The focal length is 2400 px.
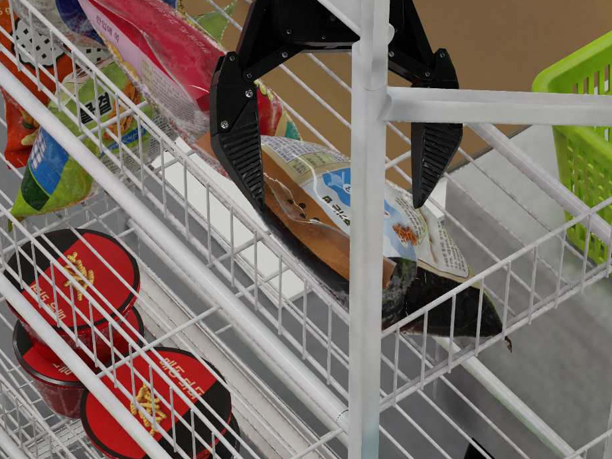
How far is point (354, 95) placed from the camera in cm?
132.5

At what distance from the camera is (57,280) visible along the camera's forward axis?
2.156 meters

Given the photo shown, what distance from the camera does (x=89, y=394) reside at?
2.093 metres

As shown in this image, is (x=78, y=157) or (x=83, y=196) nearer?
(x=78, y=157)

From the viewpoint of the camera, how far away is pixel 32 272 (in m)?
2.163

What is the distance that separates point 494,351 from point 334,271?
0.755m

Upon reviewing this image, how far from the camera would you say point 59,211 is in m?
2.931

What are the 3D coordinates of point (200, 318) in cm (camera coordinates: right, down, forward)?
(-8.7, 7.3, 197.8)

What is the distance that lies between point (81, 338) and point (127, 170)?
480 mm

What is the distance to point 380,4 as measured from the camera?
1.265 meters

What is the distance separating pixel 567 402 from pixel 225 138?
2.548ft

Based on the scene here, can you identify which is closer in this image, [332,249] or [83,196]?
[332,249]

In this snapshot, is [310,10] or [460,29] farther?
[460,29]

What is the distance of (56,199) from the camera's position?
201.1cm

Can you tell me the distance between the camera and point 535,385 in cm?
217.8

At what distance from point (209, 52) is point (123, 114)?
8.36 inches

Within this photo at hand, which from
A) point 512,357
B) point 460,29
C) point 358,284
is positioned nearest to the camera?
point 358,284

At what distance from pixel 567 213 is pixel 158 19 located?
0.585 meters

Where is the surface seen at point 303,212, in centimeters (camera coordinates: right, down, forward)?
(-0.2, -1.1, 149.3)

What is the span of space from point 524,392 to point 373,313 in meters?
0.772

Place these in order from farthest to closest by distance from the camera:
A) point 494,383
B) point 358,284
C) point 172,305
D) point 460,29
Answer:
point 460,29 > point 172,305 > point 494,383 > point 358,284

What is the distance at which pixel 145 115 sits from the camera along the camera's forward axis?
5.288ft

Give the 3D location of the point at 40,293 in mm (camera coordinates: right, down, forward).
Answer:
(-237, 57, 2146)
